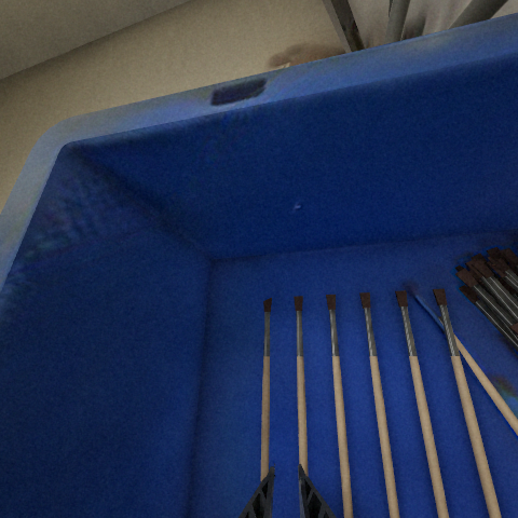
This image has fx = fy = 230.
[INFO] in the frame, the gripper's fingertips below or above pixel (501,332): below
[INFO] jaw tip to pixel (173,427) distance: 70 mm
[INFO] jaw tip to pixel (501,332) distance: 144 mm
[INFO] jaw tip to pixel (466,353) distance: 121 mm
